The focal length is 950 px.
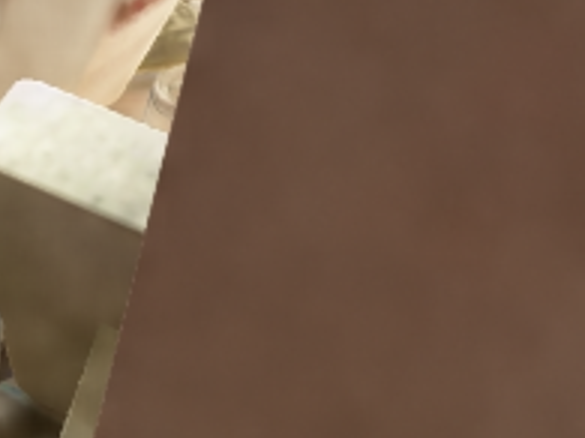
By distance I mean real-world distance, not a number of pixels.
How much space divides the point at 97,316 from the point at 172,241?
0.180 ft

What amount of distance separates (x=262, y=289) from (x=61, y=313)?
6.1 centimetres

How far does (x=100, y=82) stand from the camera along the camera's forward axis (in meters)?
0.21

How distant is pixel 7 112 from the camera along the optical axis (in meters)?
0.10

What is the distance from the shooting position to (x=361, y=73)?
0.143 ft

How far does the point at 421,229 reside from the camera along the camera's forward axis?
0.157ft

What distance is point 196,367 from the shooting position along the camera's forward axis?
6.1 cm

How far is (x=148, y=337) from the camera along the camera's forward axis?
6.1cm

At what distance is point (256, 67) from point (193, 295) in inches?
0.67

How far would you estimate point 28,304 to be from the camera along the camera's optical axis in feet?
0.36

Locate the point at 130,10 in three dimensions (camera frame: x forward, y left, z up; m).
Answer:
(0.200, 0.035, 0.044)

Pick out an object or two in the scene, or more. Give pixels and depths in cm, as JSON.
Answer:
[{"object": "brownish-pink slab", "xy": [460, 271], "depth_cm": 4.9}]

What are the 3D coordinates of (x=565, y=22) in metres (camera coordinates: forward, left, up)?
(0.039, -0.010, 0.008)

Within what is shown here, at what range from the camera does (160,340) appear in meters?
0.06
